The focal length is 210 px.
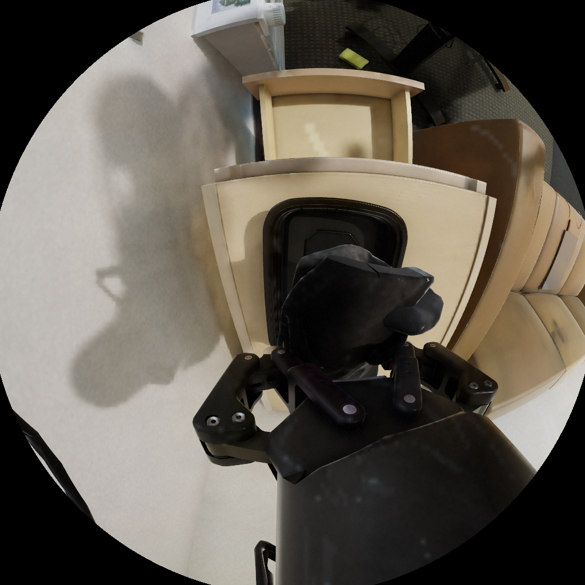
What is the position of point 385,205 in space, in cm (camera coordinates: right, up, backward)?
(10.7, 10.0, -21.1)

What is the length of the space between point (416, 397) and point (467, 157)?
21.17 inches

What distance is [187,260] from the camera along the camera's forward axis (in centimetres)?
34.1

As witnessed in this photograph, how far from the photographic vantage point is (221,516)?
0.249m

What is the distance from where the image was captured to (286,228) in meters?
0.236

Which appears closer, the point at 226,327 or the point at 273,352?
the point at 273,352

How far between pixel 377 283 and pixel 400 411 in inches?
2.35

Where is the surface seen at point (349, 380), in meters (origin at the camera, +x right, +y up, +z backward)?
(0.027, -0.042, -0.091)

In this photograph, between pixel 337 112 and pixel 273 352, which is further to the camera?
pixel 337 112

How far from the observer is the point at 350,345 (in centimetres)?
11.4

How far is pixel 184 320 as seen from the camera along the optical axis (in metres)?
0.334

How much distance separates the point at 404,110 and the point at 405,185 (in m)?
0.324

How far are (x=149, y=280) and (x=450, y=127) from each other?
28.39 inches

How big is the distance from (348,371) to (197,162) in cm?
42.4

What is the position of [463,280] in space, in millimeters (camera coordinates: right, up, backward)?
(268, 18, -251)

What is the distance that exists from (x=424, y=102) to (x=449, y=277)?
2.868ft

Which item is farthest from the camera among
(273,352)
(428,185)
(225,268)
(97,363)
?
(225,268)

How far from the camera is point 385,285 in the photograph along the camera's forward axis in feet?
0.318

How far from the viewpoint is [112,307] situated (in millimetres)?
174

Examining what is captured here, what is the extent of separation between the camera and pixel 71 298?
0.383ft

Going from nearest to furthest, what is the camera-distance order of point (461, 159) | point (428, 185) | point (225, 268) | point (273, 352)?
1. point (273, 352)
2. point (428, 185)
3. point (225, 268)
4. point (461, 159)

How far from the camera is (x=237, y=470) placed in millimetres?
356
